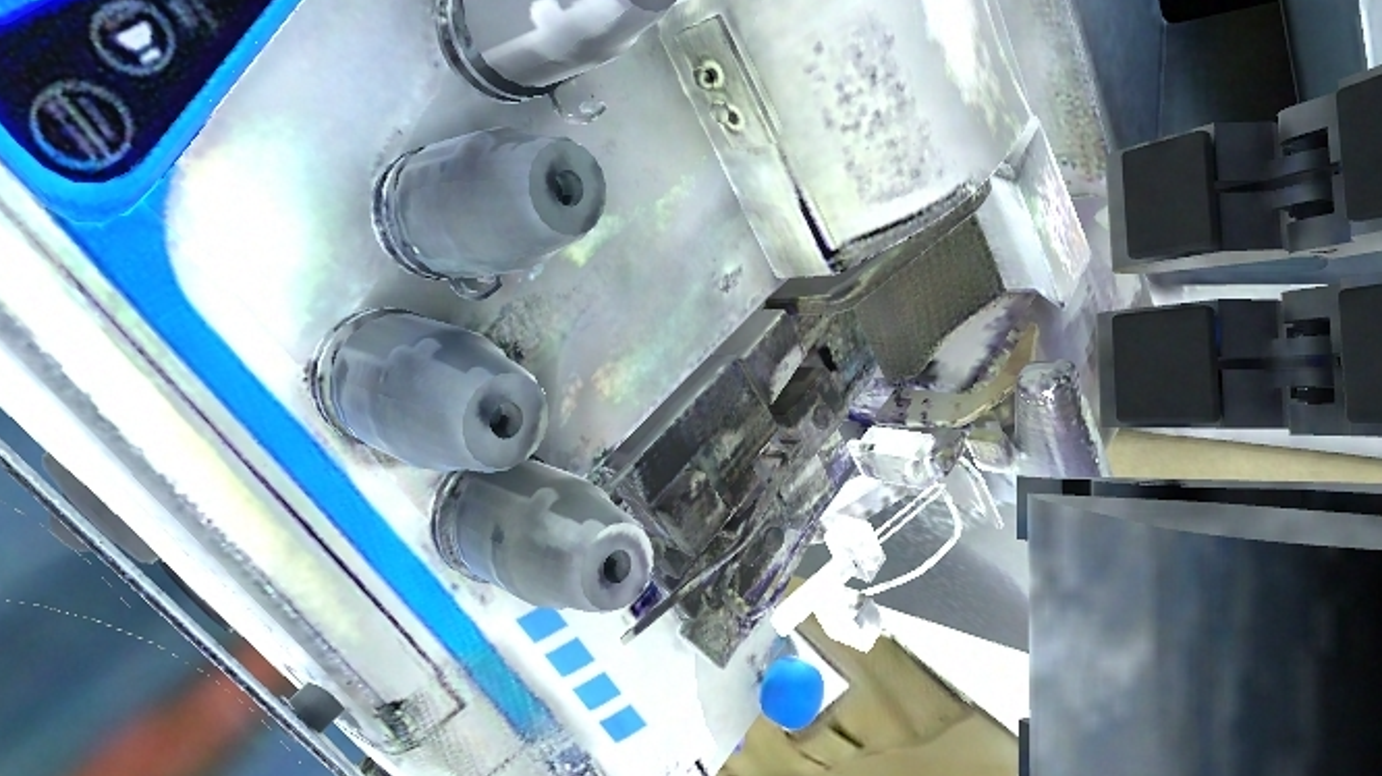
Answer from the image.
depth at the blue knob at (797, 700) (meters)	0.21
